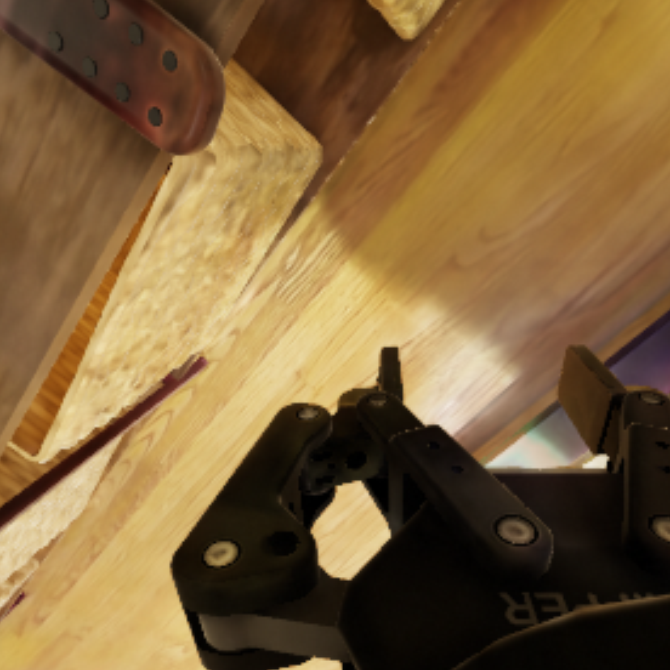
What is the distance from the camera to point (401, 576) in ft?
0.237

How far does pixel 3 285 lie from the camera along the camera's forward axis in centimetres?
28.8

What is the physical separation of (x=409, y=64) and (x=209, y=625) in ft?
1.834

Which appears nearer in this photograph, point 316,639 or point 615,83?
point 316,639

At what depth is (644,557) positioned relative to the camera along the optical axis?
0.068m

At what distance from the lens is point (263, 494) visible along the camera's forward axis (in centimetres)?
9.2

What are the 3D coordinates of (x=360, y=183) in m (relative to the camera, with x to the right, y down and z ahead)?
(0.041, -0.188, 0.666)

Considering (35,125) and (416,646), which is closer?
(416,646)

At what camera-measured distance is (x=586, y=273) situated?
61.9 cm

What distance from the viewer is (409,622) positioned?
64 mm

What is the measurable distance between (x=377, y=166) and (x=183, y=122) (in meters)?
0.473

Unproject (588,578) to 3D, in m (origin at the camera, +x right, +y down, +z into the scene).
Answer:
(0.041, 0.040, 0.068)

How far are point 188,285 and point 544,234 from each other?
0.443 metres

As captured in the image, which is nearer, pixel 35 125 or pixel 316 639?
pixel 316 639

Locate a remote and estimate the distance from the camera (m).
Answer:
(71, 10), 0.212 m

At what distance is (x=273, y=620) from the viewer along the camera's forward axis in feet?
0.244

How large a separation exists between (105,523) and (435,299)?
0.843 meters

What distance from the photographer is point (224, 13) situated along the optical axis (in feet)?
0.714
